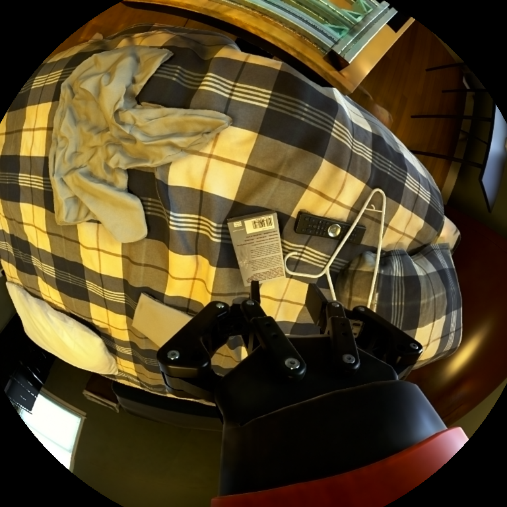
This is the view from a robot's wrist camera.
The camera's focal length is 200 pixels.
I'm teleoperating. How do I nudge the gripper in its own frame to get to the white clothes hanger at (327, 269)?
153 mm to the right, then 82 mm down, then 264 mm forward

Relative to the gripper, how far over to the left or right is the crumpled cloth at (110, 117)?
299 mm to the left

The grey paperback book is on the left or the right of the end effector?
left

